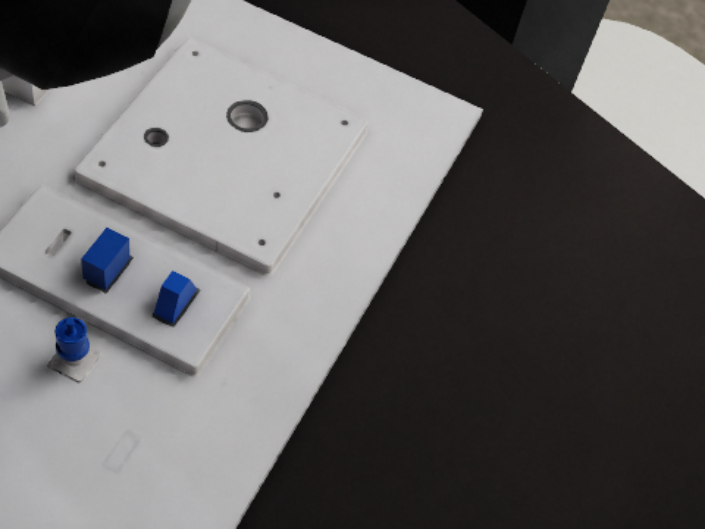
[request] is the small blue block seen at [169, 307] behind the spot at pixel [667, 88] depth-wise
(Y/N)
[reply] N
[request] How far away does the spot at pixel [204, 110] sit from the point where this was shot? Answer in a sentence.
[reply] It's about 615 millimetres away.
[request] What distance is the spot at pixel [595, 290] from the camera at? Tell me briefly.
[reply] About 601 millimetres.
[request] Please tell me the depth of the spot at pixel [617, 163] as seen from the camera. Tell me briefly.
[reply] About 651 millimetres.
